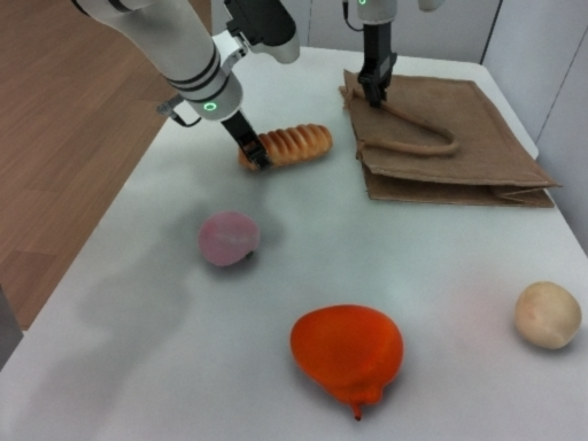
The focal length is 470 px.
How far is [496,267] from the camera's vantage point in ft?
1.76

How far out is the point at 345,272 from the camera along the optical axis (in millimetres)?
513

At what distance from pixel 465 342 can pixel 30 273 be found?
1.42m

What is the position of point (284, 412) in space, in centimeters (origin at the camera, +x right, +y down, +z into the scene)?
(-0.8, 15.6, 38.2)

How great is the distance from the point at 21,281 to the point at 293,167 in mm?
1166

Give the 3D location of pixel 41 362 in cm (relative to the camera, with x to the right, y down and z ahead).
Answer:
(-21.5, 12.1, 40.3)

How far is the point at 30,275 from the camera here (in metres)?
1.47

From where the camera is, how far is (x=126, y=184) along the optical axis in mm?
614

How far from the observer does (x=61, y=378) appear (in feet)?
1.29

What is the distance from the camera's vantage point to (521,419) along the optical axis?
1.282 feet

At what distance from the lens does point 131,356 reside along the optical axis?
413mm

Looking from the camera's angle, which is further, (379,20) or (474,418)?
(379,20)

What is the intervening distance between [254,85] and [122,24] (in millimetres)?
539

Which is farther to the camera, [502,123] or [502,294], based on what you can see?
[502,123]

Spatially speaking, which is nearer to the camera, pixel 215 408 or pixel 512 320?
pixel 215 408

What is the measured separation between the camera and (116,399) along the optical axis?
1.252ft
